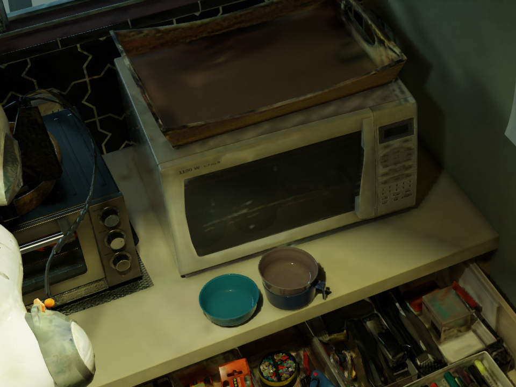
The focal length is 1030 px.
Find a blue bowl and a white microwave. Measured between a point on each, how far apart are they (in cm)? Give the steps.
Blue bowl: at (220, 298), depth ≈ 203.6 cm
White microwave: at (288, 203), depth ≈ 204.2 cm
Difference in the image plane ≈ 23.1 cm
Depth difference = 204.2 − 203.6 = 0.6 cm
Straight-line distance = √(difference in the image plane² + depth difference²) = √(23.1² + 0.6²) = 23.1 cm
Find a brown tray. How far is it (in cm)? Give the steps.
Location: (313, 41)
Edges: (139, 90), (376, 21)
Size in the image = √((376 − 139)² + (90 − 21)²) = 247 px
Physical size ≈ 50.0 cm
Depth = focal length × physical size ÷ size in the image = 1030 × 50.0 ÷ 247 = 208.5 cm
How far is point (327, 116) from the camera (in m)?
1.978
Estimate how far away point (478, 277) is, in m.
2.168
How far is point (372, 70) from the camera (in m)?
2.076
